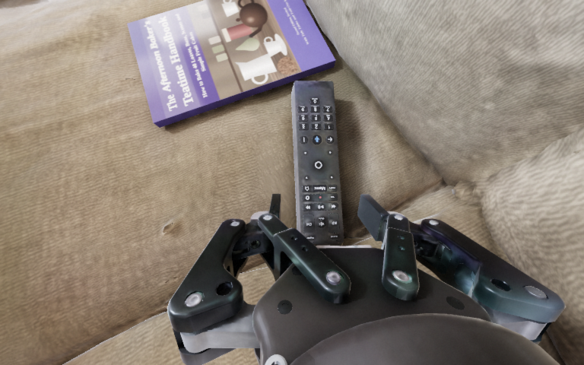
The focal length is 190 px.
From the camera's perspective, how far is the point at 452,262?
0.099 m

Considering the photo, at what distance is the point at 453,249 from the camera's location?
0.098m

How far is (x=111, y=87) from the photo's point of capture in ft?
0.778

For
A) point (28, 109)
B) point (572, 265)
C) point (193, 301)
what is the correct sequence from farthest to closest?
point (28, 109), point (572, 265), point (193, 301)

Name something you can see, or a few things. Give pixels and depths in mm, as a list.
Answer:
- black remote [315,208]: 186 mm

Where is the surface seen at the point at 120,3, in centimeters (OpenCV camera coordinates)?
(-24.3, -25.3, 26.7)

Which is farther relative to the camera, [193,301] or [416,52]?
[416,52]

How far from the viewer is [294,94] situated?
0.201m

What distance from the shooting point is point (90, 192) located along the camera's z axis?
0.690 feet

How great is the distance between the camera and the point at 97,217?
0.677 ft

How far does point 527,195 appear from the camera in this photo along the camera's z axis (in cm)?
15.0

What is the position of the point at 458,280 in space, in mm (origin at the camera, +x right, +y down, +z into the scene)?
(87, 51, 98)

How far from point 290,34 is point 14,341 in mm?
449

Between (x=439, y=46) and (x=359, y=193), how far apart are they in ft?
0.454

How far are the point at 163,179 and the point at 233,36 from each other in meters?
0.197

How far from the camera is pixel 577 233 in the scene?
0.124m

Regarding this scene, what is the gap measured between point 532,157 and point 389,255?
0.571ft

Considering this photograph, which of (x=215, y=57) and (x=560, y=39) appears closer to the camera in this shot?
(x=560, y=39)
